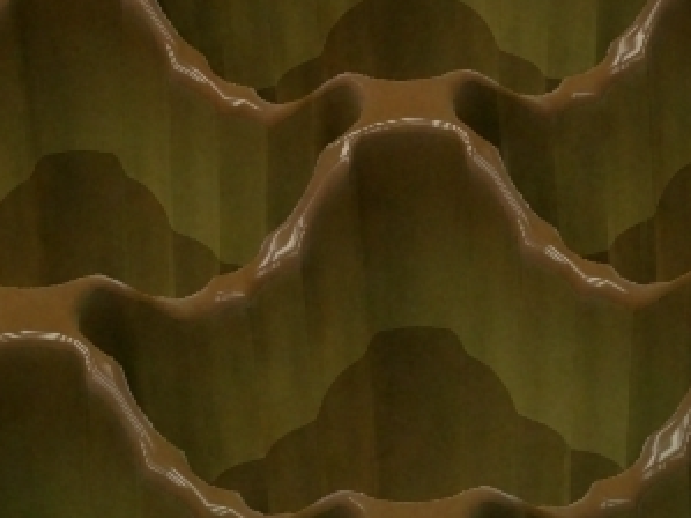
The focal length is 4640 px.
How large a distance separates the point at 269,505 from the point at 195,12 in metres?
0.06

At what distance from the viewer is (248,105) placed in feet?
1.34

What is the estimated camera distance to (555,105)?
1.337 feet

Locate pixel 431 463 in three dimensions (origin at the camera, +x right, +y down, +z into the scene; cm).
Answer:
(0.7, 1.8, 40.6)

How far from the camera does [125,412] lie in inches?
14.32

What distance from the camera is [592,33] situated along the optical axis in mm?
437

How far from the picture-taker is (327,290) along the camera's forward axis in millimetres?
393

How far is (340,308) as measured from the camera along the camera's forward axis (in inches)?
15.54

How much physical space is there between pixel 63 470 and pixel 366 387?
3.8 centimetres

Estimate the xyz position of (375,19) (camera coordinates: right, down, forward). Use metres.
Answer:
(0.003, -0.023, 0.452)

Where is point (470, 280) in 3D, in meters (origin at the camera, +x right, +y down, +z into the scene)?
(0.011, 0.002, 0.394)

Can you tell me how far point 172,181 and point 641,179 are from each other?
0.04 metres

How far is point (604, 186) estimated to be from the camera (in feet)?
1.36

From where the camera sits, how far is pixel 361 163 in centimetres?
39.1

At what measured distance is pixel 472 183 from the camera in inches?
15.32

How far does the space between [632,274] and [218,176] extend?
1.55 inches
